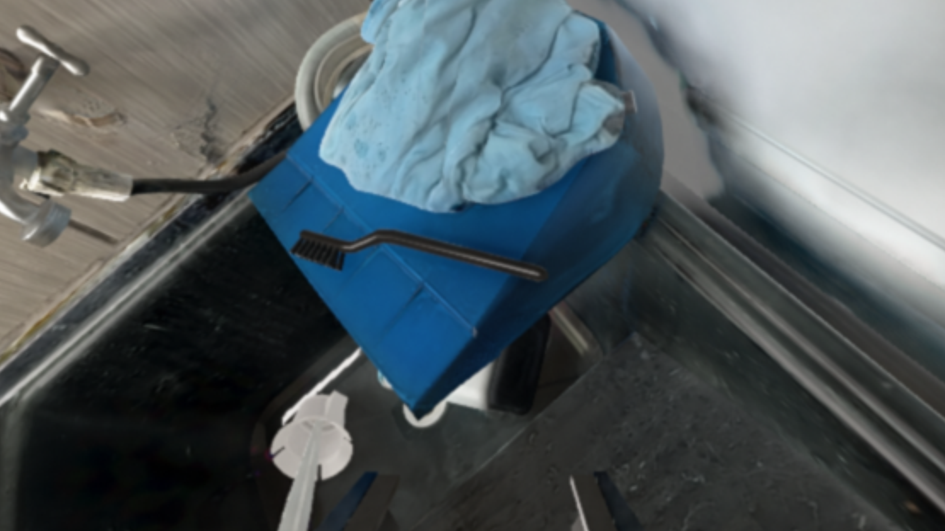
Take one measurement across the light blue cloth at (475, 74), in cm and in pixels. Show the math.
Actual size: about 15.7 cm
Edges: (335, 166), (573, 10)
Size in the image = sqrt((573 - 335)^2 + (166 - 10)^2) = 285 px
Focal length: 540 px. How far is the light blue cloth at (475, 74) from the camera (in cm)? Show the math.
Depth = focal length * actual size / size in the image = 540 * 15.7 / 285 = 29.7 cm
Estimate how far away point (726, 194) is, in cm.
46.5
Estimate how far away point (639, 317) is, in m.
0.413
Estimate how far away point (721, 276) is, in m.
0.304
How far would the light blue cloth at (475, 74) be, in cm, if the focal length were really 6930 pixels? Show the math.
Depth = focal length * actual size / size in the image = 6930 * 15.7 / 285 = 381.8 cm
